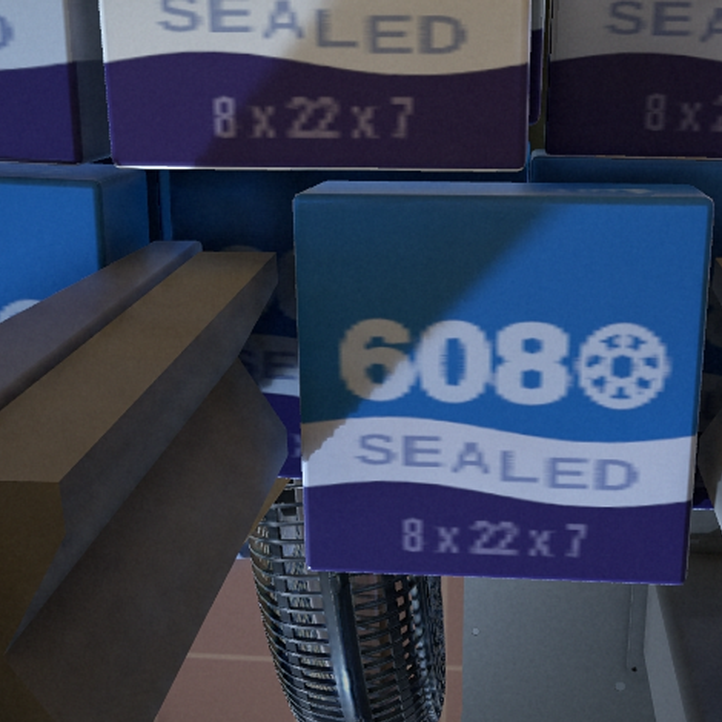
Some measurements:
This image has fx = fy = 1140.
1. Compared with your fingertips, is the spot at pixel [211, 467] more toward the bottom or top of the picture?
bottom
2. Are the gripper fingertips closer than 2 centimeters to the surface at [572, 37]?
no
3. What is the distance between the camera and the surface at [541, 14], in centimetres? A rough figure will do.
11
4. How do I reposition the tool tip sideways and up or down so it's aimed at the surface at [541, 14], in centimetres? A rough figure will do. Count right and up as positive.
[+0, +3]
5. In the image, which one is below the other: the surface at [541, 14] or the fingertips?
the fingertips
